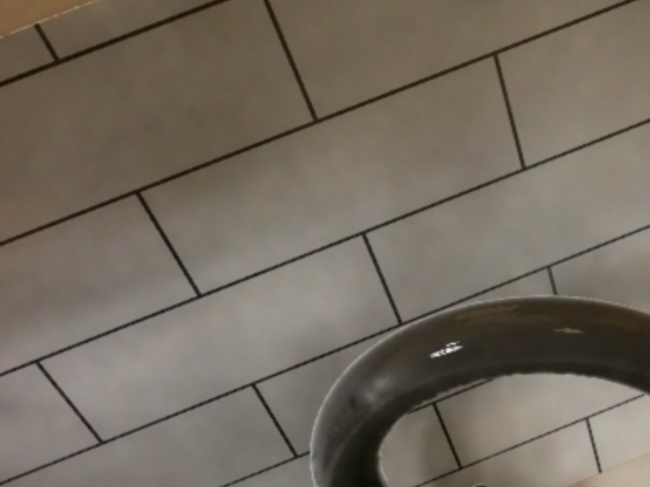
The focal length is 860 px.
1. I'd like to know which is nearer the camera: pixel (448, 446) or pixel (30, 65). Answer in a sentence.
Pixel (30, 65) is closest.
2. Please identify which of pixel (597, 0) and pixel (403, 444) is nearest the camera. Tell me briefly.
Closer: pixel (597, 0)
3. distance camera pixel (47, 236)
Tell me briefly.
22.9 cm from the camera.
